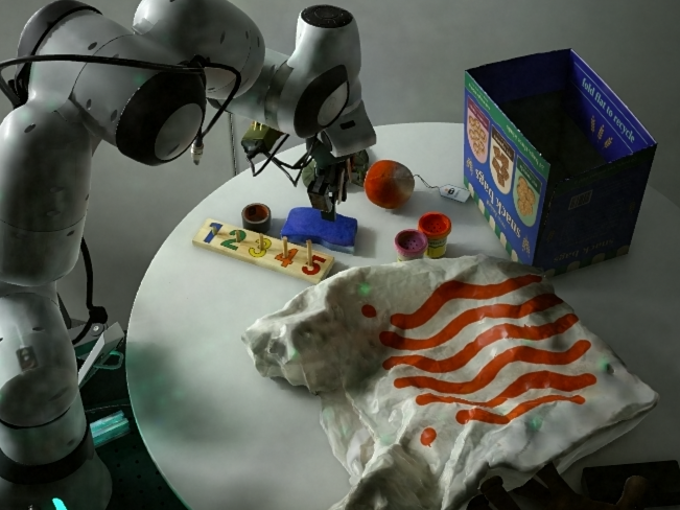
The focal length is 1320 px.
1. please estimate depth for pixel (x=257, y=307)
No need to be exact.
About 2.0 m.
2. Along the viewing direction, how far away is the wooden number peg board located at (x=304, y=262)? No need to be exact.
The depth is 2.0 m.
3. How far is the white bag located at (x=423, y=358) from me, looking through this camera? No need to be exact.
Its depth is about 1.8 m.
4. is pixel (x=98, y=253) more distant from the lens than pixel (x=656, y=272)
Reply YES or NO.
YES.
